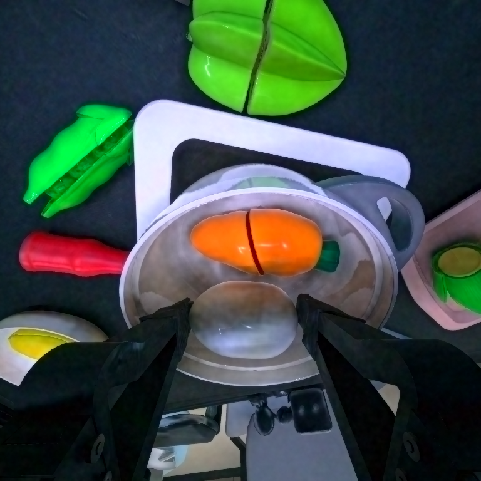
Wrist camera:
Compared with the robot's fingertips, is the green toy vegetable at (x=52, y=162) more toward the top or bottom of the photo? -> The green toy vegetable at (x=52, y=162) is nearer the top of the photo than the robot's fingertips.
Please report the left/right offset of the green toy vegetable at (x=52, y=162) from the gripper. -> Roughly 11.0 cm left for the green toy vegetable at (x=52, y=162).
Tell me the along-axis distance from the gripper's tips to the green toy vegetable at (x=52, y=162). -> 1.6 cm ahead.
